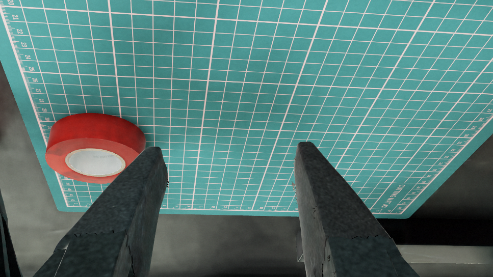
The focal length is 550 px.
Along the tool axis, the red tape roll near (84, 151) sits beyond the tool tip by 16 cm.
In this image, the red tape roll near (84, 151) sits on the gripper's left.
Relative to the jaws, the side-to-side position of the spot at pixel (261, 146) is 2 cm right.
